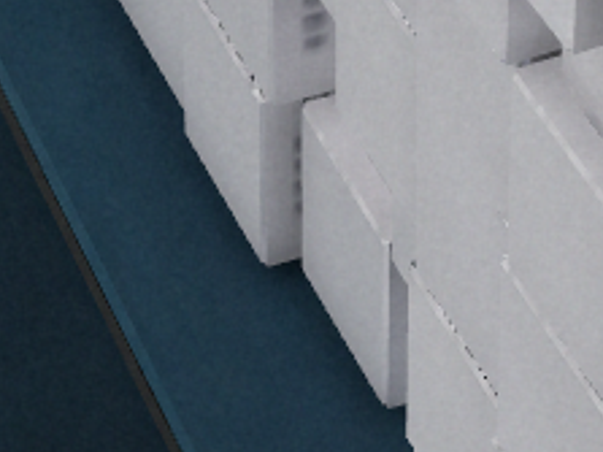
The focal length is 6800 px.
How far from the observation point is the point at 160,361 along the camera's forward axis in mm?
1443

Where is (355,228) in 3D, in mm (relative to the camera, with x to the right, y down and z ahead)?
(11, 1, 1416)

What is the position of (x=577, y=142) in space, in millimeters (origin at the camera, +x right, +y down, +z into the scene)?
(49, -15, 1207)

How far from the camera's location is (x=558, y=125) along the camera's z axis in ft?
3.972

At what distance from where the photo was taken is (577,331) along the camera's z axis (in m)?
1.227

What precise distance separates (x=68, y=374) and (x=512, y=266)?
223 mm

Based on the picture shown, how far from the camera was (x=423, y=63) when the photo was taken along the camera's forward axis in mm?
1278

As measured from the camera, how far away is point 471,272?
50.77 inches

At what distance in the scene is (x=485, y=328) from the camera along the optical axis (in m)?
1.291

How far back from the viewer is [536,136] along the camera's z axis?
1218 mm

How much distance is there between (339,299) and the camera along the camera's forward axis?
1441 mm

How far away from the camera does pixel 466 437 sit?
131.8cm

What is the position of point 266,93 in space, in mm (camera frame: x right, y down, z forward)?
(-7, -28, 1430)
